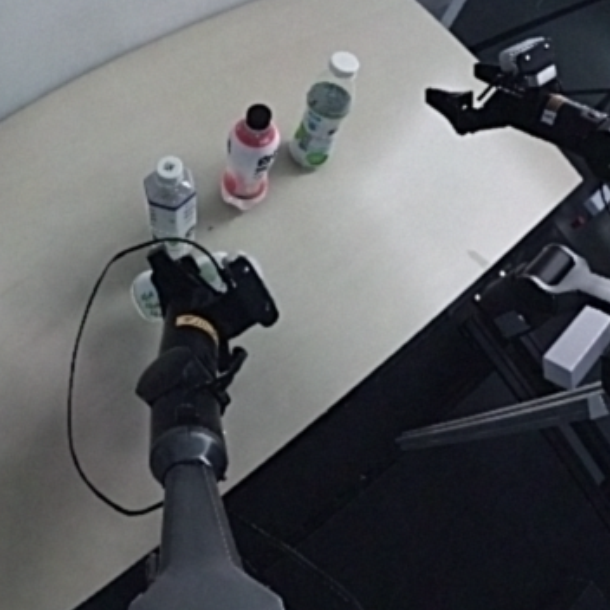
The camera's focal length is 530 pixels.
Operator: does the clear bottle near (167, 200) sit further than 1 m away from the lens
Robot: Nope.
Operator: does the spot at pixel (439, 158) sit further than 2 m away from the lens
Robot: Nope.
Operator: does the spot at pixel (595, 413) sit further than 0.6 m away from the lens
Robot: Nope.
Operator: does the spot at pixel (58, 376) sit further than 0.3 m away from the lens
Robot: Yep.
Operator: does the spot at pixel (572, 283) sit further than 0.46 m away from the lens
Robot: Yep.
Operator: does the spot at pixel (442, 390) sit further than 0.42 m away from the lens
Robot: Yep.
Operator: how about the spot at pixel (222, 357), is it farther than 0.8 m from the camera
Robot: Nope.
